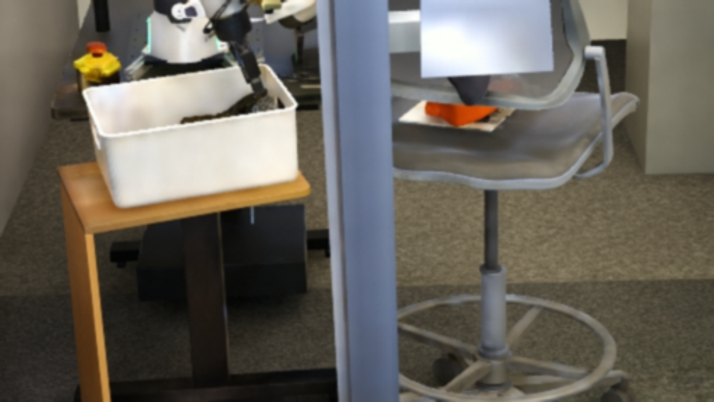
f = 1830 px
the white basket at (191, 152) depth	3.47 m
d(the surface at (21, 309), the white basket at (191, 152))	1.37 m
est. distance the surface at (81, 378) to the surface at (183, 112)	0.60 m
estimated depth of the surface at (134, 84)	3.68 m
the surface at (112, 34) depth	4.25 m
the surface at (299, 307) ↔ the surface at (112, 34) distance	0.87 m
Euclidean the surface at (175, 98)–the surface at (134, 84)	0.09 m
